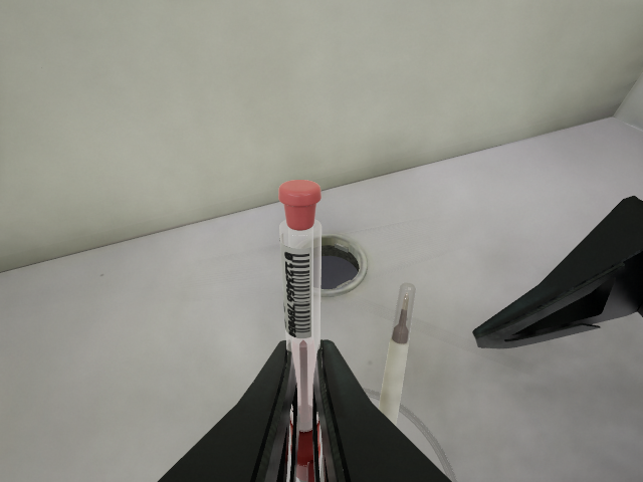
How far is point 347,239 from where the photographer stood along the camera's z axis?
11.37 inches

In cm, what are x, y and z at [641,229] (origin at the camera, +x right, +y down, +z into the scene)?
(11.6, -0.4, 11.4)

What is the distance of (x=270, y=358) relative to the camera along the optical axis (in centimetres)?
8.1

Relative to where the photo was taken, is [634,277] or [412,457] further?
[634,277]

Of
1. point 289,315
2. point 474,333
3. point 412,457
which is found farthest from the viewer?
point 474,333

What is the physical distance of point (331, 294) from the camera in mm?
249

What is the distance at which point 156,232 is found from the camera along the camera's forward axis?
1.014 ft

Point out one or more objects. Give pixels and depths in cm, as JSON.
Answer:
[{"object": "white pen", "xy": [394, 397], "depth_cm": 11.4}, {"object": "beige cable hole grommet", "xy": [338, 240], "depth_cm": 29.1}]

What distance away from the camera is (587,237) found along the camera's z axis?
0.413 feet

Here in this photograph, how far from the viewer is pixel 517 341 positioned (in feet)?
0.476

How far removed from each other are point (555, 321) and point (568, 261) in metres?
0.036

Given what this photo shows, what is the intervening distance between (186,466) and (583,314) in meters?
0.175

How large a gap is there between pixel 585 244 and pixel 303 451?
13.3 cm

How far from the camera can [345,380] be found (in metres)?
0.070

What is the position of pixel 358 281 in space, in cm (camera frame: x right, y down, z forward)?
(3.0, 3.3, 25.6)

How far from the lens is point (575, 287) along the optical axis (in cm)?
12.3

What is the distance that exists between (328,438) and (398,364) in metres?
0.066

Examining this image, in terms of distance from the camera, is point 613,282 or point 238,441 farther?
point 613,282
